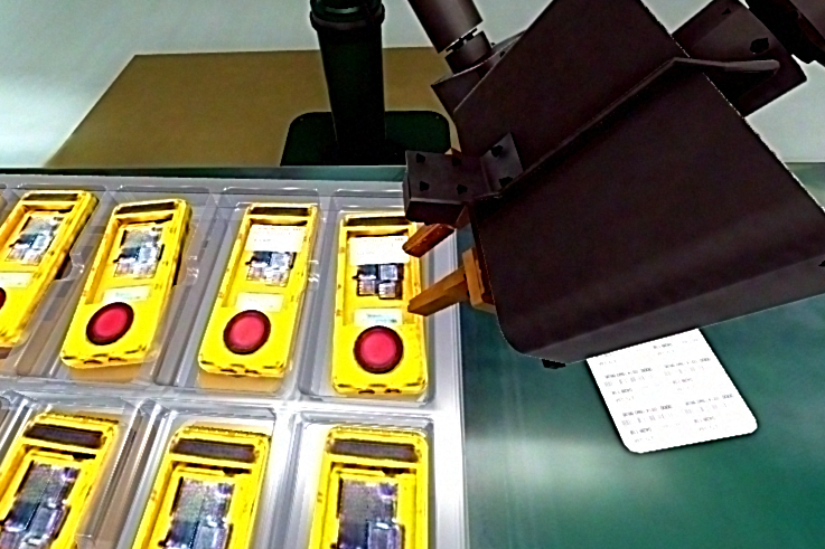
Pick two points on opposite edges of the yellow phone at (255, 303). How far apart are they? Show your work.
Real size ≈ 13.8 cm
Edges: (238, 374), (281, 203)
Apparent size = √((281 - 238)² + (374 - 203)²) = 176 px
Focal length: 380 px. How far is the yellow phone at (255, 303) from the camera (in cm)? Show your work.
Depth = focal length × real size / apparent size = 380 × 13.8 / 176 = 29.8 cm
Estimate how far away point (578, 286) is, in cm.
11.8
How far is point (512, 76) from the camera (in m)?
0.174
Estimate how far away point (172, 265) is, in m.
0.302
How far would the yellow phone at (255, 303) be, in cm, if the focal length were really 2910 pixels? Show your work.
Depth = focal length × real size / apparent size = 2910 × 13.8 / 176 = 228.2 cm
